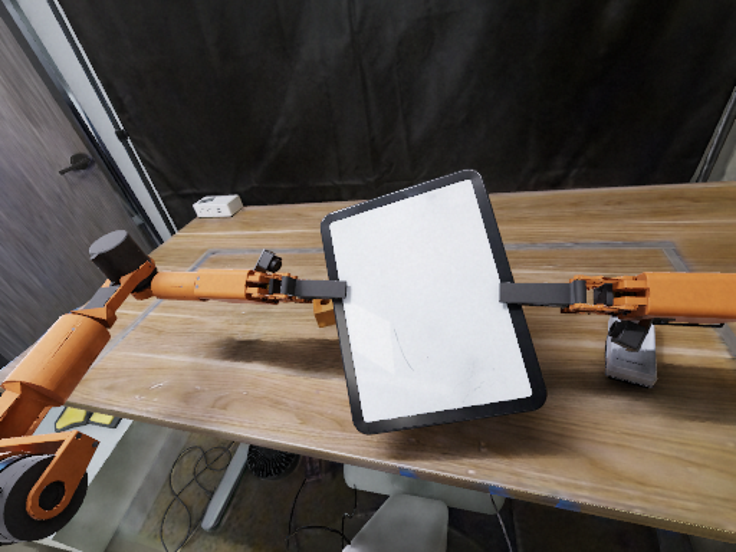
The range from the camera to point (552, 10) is 704 mm.
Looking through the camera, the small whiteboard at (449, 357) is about 397 mm away.
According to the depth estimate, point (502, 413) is 369 mm from the camera.
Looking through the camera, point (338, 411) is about 505 mm away.
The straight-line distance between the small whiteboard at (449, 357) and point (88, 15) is 1247 mm.
